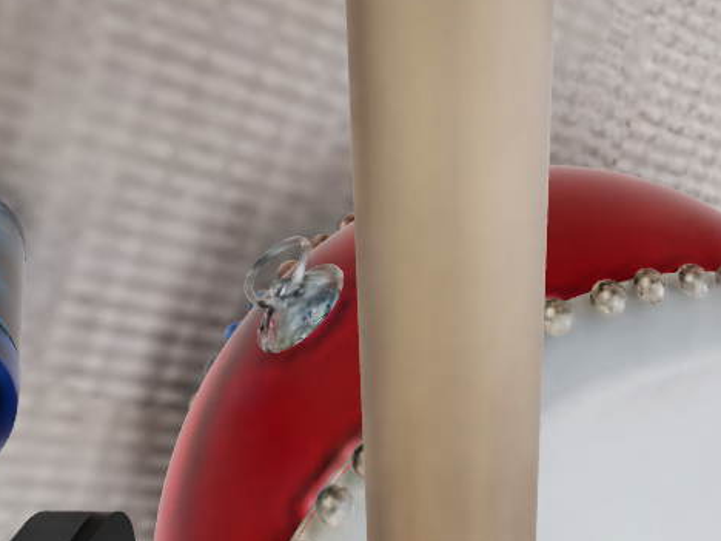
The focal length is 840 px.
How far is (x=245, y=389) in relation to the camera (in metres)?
0.224

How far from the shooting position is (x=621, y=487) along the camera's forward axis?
0.202 m

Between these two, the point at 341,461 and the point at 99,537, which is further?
the point at 341,461

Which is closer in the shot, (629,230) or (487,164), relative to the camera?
(487,164)

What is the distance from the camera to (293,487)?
19.8 centimetres

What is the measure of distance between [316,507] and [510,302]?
138 mm

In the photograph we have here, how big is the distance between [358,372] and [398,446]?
0.437ft

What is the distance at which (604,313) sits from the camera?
195 mm

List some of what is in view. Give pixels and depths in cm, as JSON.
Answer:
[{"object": "wooden drumstick", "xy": [436, 94], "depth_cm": 5.7}]

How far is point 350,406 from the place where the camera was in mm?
198

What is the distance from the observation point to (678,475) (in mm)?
207

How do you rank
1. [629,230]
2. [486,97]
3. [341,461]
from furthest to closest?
[629,230]
[341,461]
[486,97]

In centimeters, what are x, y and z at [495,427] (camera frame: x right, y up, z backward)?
(1.1, -1.2, -6.7)

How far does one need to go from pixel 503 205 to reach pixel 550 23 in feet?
0.045

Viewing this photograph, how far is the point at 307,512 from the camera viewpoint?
194mm

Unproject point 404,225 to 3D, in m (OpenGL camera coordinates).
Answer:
(0.003, 0.003, -0.061)

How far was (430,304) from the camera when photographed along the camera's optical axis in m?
0.063

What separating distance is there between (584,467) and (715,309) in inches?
2.06
